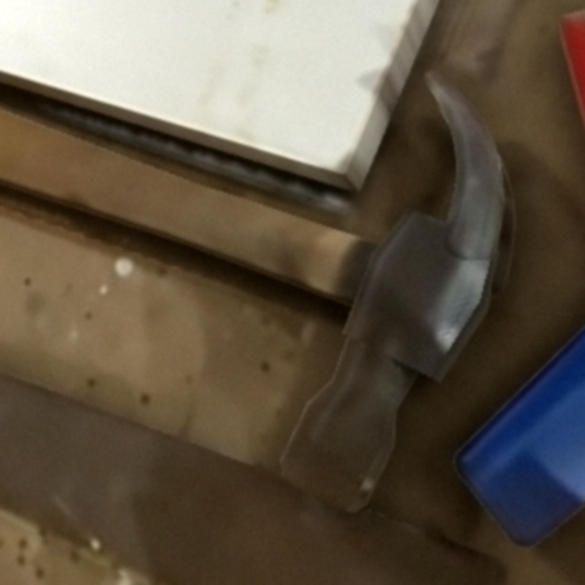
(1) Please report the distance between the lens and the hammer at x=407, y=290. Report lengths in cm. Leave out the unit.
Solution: 23.1
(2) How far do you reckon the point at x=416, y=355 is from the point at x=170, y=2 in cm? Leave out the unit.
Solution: 16.6
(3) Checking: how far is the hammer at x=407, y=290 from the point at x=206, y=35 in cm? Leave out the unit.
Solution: 12.6
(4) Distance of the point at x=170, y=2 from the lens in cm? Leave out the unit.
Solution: 29.1
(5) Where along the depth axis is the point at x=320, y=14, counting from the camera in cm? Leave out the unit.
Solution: 26.8
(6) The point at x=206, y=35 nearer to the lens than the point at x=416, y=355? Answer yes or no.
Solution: No
